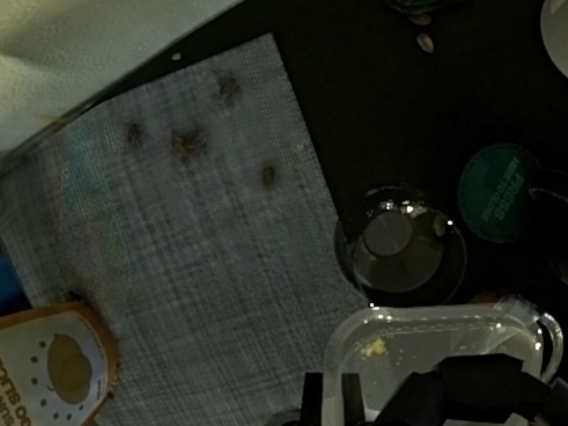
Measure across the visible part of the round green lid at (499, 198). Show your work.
Actual span ≈ 8.6 cm
Opposite edges: (499, 142), (499, 243)
Span in pixels = 243 − 142 = 101 px
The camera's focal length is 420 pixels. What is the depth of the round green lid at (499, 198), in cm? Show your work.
Depth = focal length × actual span / span in pixels = 420 × 8.6 / 101 = 35.8 cm
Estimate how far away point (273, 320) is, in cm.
35.7
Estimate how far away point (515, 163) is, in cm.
33.7
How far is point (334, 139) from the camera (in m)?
0.34
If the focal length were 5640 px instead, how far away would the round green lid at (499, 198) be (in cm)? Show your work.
Depth = focal length × actual span / span in pixels = 5640 × 8.6 / 101 = 480.2 cm
